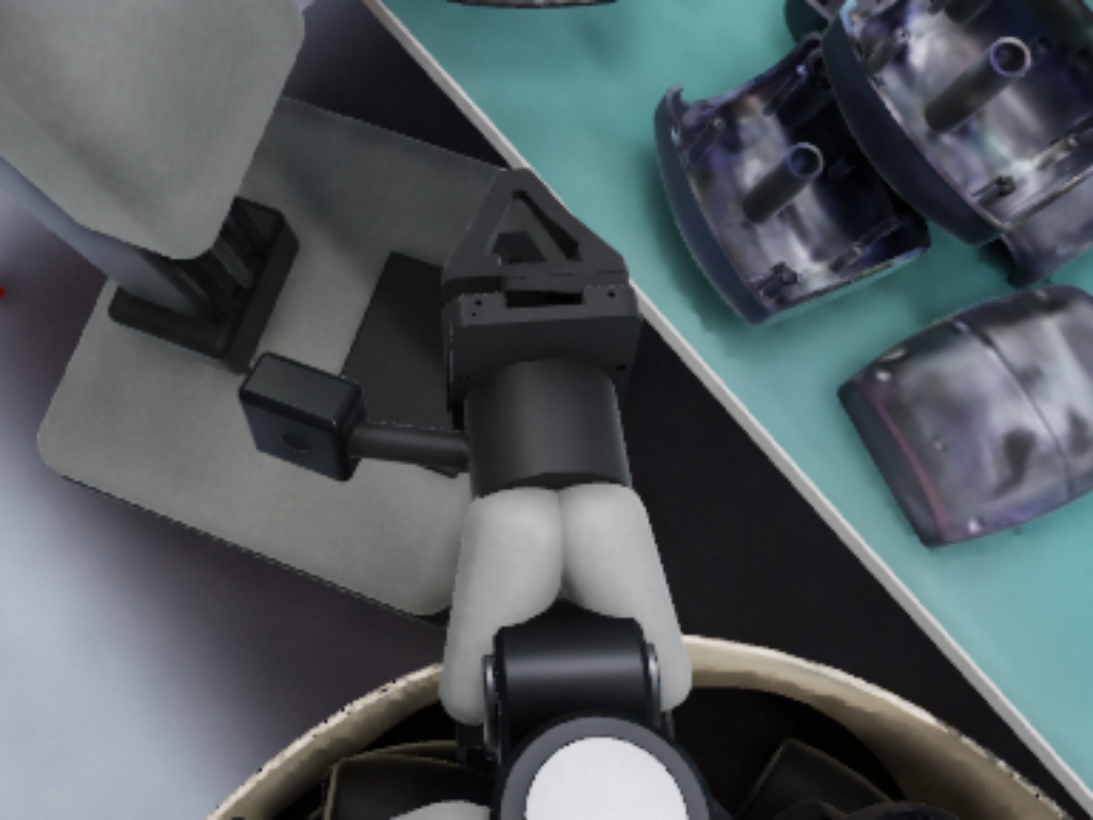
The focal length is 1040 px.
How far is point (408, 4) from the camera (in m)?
0.59
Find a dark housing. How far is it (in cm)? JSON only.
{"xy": [1060, 411], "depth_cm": 47.3}
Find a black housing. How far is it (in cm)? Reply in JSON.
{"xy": [954, 132], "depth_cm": 49.8}
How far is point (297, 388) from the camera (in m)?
0.37
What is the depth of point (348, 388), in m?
0.37
